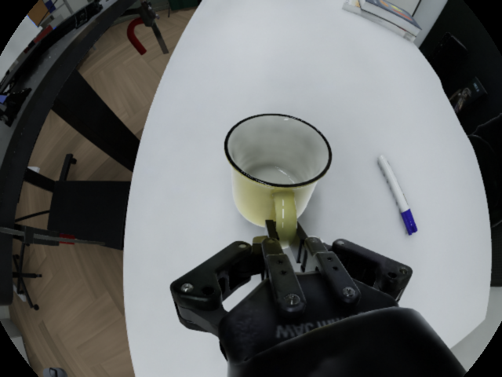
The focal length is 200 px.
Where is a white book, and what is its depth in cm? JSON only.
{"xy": [349, 4], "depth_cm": 40.9}
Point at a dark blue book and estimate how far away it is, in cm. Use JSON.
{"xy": [377, 7], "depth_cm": 35.9}
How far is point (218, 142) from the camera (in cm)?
27.8
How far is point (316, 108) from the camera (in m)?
0.293
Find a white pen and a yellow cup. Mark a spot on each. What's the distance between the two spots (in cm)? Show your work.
White pen: pixel (381, 159), depth ≈ 25.1 cm
Yellow cup: pixel (280, 171), depth ≈ 24.8 cm
Offset in the image plane ≈ 16.4 cm
Depth offset = 25.1 - 24.8 = 0.3 cm
Total distance = √(offset in the image plane² + depth offset²) = √(16.4² + 0.3²) = 16.4 cm
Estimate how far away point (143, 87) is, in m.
1.266
